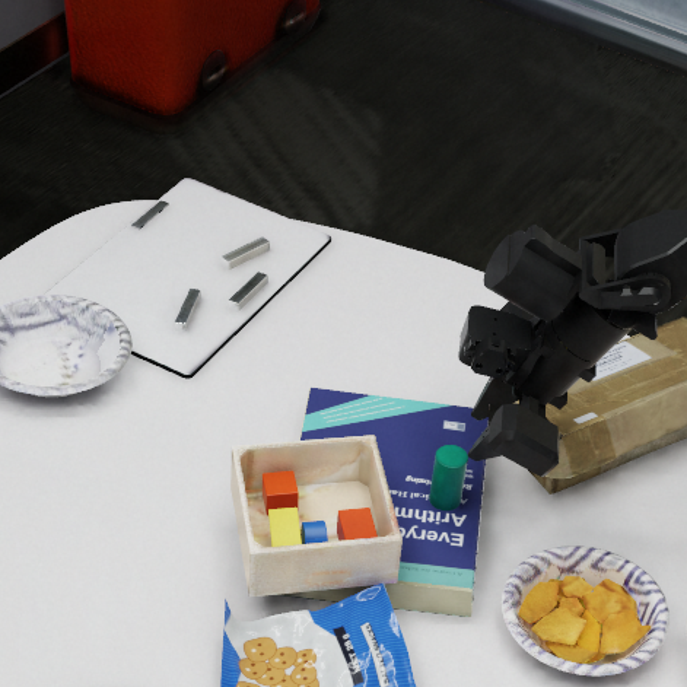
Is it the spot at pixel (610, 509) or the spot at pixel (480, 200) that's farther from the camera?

The farther one is the spot at pixel (480, 200).

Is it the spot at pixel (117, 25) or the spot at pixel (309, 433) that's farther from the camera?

The farther one is the spot at pixel (117, 25).

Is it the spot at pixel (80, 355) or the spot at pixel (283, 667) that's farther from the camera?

The farther one is the spot at pixel (80, 355).

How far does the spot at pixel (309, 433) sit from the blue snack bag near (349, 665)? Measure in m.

My estimate is 0.28 meters.

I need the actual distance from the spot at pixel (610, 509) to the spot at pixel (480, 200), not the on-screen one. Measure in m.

Just about 1.74 meters.

